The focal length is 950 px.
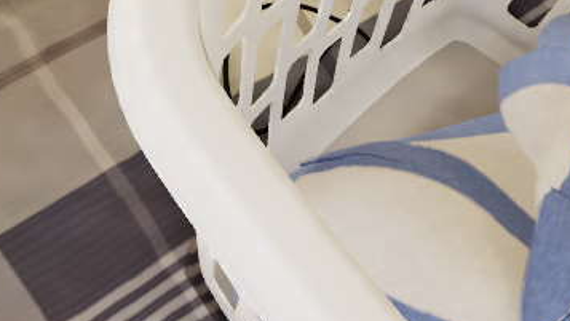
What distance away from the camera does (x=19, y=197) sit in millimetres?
506

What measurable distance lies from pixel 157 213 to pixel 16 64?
120 millimetres

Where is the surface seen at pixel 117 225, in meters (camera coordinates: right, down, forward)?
(-0.092, 0.036, 0.516)

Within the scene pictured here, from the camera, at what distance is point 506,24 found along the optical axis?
0.630 m

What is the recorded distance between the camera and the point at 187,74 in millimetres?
284

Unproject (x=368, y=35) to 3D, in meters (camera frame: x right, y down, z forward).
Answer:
(0.052, -0.080, 0.616)

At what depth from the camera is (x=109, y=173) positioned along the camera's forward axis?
527 millimetres

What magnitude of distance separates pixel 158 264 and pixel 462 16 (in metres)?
0.263

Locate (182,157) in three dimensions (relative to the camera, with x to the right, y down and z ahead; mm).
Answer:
(-30, -1, 277)

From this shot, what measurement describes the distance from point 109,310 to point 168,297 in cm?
3.3

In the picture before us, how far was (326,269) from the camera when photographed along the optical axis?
267 mm

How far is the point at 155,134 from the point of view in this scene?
28.4 cm

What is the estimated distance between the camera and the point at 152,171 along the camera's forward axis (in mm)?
535

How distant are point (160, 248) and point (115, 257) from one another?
0.084ft

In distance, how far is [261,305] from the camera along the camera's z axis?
277 millimetres

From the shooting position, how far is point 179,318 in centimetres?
50.7

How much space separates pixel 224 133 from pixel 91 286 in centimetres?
24.6
